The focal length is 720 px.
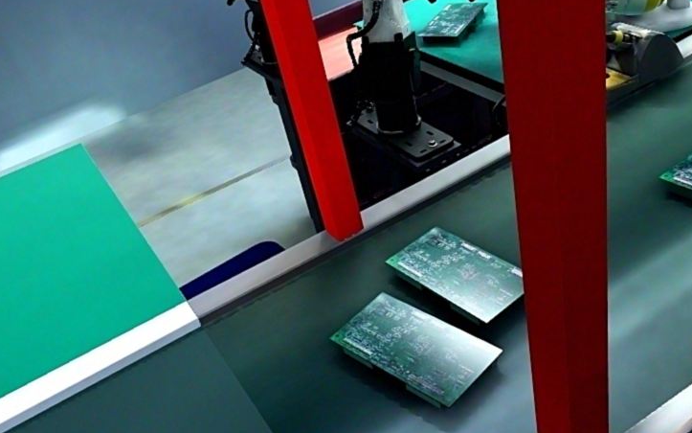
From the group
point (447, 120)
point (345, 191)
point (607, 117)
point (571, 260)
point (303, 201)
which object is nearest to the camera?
point (571, 260)

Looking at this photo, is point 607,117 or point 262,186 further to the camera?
point 262,186

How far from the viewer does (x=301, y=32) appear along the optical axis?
77.8cm

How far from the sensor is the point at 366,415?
2.317 feet

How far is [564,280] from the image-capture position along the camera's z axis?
0.441 m

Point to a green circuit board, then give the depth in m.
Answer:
(446,22), 1.428 m

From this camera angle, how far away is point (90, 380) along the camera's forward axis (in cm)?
82.2

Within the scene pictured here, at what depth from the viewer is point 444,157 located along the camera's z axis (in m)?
1.065

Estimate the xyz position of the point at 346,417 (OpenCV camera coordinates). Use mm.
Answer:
(0, 197, 710)

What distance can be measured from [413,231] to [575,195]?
0.524 m

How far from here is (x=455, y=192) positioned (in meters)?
0.985

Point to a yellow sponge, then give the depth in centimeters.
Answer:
(611, 76), 108.3 centimeters

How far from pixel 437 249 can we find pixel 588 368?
37.7 cm

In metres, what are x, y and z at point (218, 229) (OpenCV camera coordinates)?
(-0.427, 0.043, 2.427)

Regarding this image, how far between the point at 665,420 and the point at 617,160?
43.5 centimetres

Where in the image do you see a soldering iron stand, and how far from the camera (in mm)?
(654, 50), 1061 mm

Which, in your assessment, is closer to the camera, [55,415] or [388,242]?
[55,415]

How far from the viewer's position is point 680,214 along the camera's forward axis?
85.0 centimetres

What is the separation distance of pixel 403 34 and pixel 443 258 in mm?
373

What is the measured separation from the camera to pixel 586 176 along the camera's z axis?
0.409m
